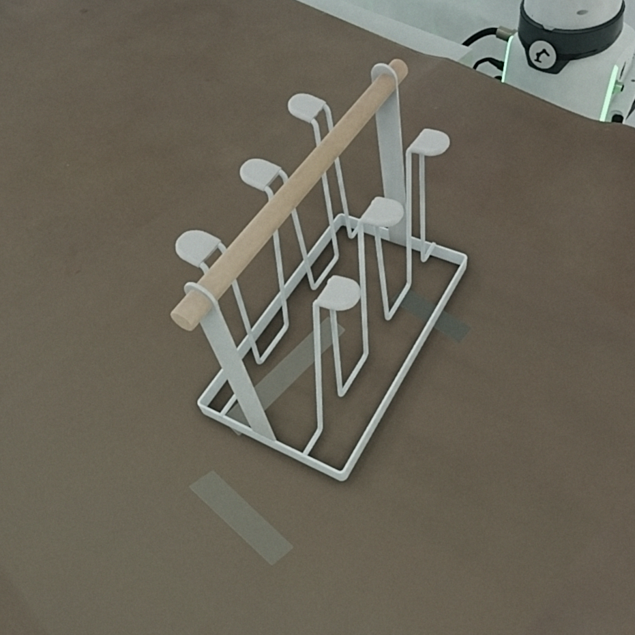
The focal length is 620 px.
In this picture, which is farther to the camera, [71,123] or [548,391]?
[71,123]

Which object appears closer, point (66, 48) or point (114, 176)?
point (114, 176)

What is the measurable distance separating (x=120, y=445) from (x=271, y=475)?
12.4 centimetres

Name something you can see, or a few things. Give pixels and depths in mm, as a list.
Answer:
- white cup holder (200, 307): 328 mm

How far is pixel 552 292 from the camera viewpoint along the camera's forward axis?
52.5cm

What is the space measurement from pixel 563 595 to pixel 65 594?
33.2 centimetres

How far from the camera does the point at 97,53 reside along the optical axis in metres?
0.87

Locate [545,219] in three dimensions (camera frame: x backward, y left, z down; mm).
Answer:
(-574, -215, -92)

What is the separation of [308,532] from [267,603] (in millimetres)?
53

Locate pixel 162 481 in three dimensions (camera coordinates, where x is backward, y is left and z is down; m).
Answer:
(-0.468, 0.115, 0.123)

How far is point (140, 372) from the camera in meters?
0.53

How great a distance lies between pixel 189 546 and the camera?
1.431ft

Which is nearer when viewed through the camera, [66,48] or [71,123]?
[71,123]

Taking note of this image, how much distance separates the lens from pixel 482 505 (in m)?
0.42

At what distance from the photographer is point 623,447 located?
0.43m

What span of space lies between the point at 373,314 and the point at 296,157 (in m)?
0.23

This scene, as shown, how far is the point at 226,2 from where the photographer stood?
2.986 feet

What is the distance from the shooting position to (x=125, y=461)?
1.582 feet
